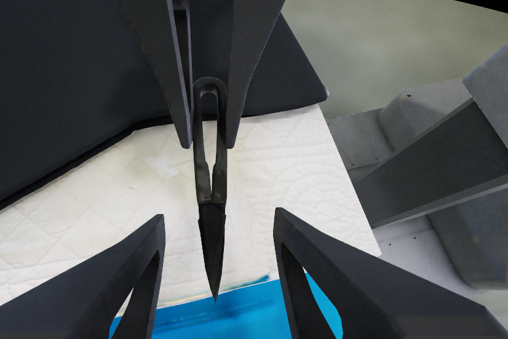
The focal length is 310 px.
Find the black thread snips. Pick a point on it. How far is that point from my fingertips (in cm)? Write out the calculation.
Where the fingertips would meet: at (219, 223), depth ≈ 12.7 cm
Black thread snips: at (211, 253), depth ≈ 11.8 cm
Forward = object depth − fingertip depth = 11.8 − 12.7 = -0.9 cm
Right of the fingertips ≈ -0.3 cm
Down from the fingertips ≈ 0.9 cm
Distance = √(forward² + right² + down²) = √((-0.9)² + (-0.3)² + 0.9²) = 1.3 cm
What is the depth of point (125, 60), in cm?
26.9
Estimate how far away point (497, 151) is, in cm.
40.7
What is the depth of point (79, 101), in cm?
25.1
